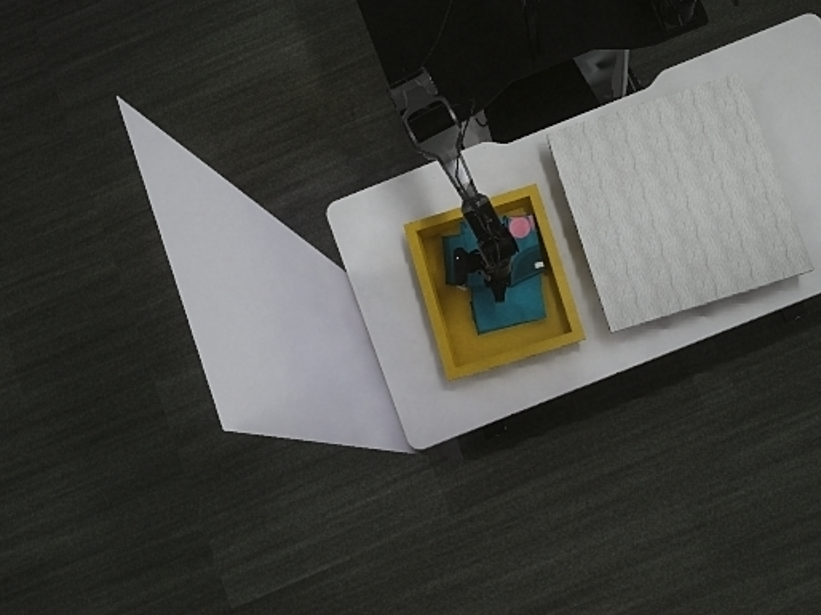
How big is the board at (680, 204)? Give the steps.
Real size ≈ 44.9 cm
Edge pixels: (647, 102), (712, 301)
Size in pixels = √((712 − 647)² + (301 − 102)²) = 209 px
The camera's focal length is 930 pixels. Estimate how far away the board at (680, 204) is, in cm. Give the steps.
Distance = focal length × real size ÷ size in pixels = 930 × 44.9 ÷ 209 = 199.8 cm
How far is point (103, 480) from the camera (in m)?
2.814
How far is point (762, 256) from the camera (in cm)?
190.5
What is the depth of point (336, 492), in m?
2.749
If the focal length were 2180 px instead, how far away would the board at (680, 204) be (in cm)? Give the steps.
Distance = focal length × real size ÷ size in pixels = 2180 × 44.9 ÷ 209 = 468.3 cm
